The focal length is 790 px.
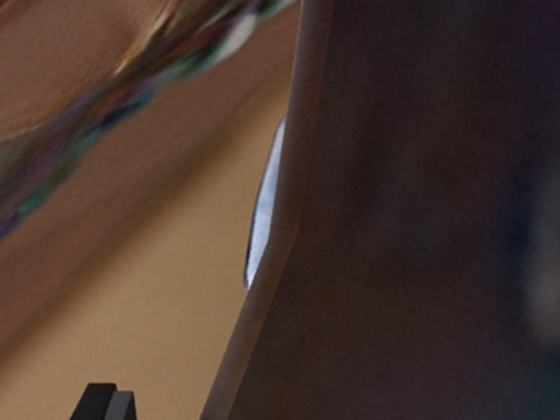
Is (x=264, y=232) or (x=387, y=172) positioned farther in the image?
(x=264, y=232)

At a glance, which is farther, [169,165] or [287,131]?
[169,165]

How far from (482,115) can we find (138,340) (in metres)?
0.245

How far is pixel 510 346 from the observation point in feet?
0.357

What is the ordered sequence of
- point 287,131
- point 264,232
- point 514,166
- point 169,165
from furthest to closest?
1. point 169,165
2. point 264,232
3. point 287,131
4. point 514,166

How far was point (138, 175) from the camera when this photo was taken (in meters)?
0.294

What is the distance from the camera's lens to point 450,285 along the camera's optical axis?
10.8 centimetres

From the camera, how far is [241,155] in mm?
339

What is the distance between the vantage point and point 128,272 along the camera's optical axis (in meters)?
0.331

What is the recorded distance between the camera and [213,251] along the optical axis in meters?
0.332

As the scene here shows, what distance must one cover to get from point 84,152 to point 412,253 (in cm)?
14.4

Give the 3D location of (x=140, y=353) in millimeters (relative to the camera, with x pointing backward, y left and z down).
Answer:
(-325, 57, 59)

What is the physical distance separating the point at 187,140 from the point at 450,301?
0.709ft

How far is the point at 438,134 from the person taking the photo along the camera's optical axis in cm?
10.8

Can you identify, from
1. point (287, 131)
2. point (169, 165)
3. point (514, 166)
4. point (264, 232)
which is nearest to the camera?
point (514, 166)

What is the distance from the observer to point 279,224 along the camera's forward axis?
4.97 inches

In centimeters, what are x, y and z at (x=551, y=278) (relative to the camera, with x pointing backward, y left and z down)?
(-10.8, -3.7, 0.9)

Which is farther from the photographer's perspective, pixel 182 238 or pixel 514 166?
pixel 182 238

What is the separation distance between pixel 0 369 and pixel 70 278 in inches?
1.81

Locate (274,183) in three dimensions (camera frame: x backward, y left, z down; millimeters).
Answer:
(-163, 1, -5)

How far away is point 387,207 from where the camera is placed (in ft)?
0.361

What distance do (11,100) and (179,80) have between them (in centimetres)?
8.5

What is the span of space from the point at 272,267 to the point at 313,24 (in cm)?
3.8
